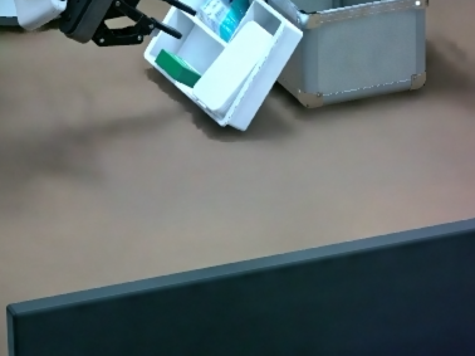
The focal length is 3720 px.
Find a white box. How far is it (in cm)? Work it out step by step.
Position in the image: (224, 78)
Edge pixels: (204, 108), (256, 23)
Size in the image = √((256 - 204)² + (108 - 23)²) = 100 px
Actual size ≈ 11.7 cm
Depth = focal length × actual size / size in the image = 3720 × 11.7 / 100 = 435.2 cm
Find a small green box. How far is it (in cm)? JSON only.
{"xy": [191, 74], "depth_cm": 437.3}
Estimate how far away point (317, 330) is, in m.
3.294
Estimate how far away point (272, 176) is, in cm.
416.2
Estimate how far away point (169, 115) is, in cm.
433.3
